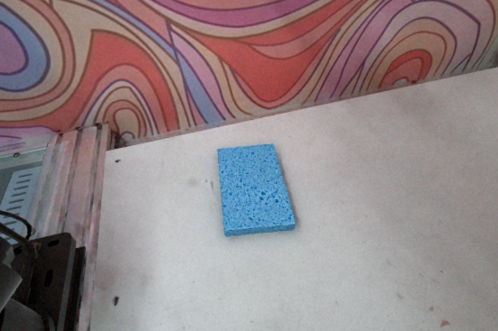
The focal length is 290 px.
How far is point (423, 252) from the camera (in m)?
0.281
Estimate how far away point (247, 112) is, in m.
0.519
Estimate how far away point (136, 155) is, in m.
0.403
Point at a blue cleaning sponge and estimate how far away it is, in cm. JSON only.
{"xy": [253, 179], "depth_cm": 34.0}
